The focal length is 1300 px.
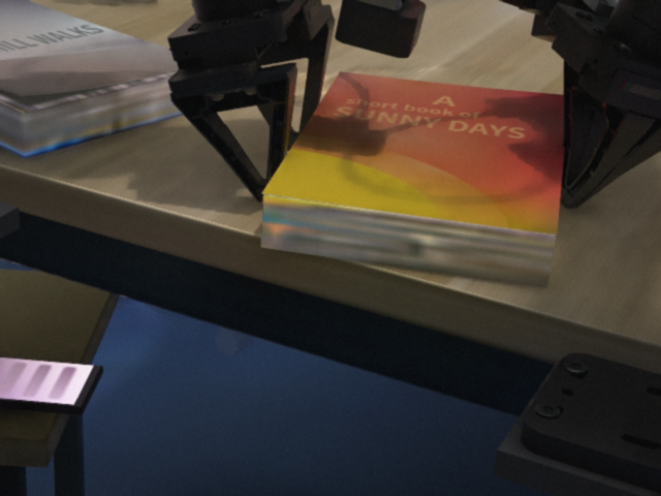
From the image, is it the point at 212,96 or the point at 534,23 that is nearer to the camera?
the point at 212,96

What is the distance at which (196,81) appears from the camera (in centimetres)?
68.6

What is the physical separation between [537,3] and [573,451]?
342 millimetres

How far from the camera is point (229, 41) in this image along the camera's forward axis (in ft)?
2.250

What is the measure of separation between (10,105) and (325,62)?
188 mm

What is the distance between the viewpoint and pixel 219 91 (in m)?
0.687

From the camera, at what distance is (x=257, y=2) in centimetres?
70.3

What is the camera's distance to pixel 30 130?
2.489ft

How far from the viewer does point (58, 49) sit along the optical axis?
858 mm

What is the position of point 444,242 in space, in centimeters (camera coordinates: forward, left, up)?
(65.3, -5.7, 0.3)

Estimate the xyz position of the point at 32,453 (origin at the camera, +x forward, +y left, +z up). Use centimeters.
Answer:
(101.5, 23.3, -16.0)

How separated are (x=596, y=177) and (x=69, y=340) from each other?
23.30 inches

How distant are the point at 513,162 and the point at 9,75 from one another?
31.1 centimetres

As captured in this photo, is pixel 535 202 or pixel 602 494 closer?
pixel 602 494

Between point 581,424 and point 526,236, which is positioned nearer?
point 581,424

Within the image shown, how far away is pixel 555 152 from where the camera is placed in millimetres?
742

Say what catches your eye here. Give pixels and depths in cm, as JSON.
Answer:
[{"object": "book", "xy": [404, 203], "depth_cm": 66.3}]

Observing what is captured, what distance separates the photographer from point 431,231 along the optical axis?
2.141 ft
